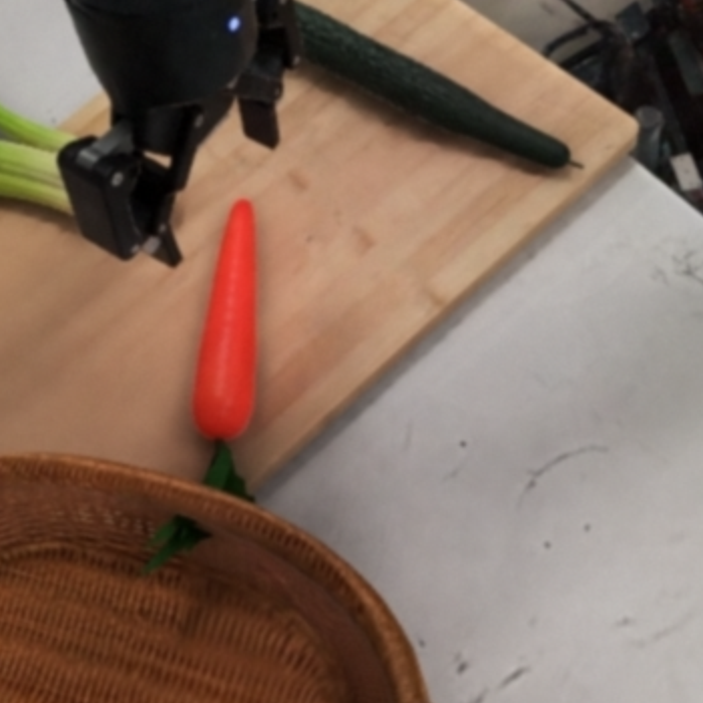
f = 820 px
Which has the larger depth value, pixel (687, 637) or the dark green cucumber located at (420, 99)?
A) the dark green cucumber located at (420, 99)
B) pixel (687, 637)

A

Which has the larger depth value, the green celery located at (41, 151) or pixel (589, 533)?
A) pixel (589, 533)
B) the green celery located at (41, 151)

B

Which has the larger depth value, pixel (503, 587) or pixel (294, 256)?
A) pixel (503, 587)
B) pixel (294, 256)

B

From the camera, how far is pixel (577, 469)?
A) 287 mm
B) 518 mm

B

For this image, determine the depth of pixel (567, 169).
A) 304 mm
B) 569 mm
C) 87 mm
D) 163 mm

B

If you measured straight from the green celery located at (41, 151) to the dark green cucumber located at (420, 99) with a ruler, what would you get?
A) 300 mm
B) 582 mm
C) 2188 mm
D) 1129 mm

A

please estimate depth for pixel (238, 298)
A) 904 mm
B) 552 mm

B

